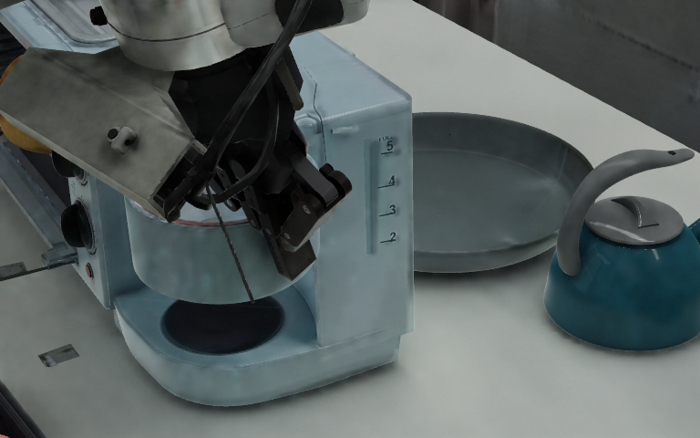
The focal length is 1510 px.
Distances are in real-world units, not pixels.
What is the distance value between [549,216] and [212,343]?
35.7cm

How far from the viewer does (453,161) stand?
1.342m

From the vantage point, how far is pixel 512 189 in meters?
1.293

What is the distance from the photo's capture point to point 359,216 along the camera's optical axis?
3.225ft

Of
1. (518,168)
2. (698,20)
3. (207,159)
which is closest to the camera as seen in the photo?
(207,159)

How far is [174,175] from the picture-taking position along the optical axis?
671 millimetres

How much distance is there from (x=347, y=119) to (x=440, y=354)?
8.54 inches

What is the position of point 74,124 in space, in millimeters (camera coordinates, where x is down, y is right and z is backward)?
(-44, -130, -711)

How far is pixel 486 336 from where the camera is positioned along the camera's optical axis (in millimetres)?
1098

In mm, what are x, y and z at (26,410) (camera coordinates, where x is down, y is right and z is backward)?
(130, -219, -1024)

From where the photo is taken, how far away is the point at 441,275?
117.5 cm

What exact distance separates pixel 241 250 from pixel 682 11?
1.018 meters

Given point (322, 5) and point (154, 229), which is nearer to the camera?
point (322, 5)

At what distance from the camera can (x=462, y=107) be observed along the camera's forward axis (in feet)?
4.753

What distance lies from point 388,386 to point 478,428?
0.076m

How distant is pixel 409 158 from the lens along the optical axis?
0.983m

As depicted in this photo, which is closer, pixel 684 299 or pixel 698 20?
pixel 684 299
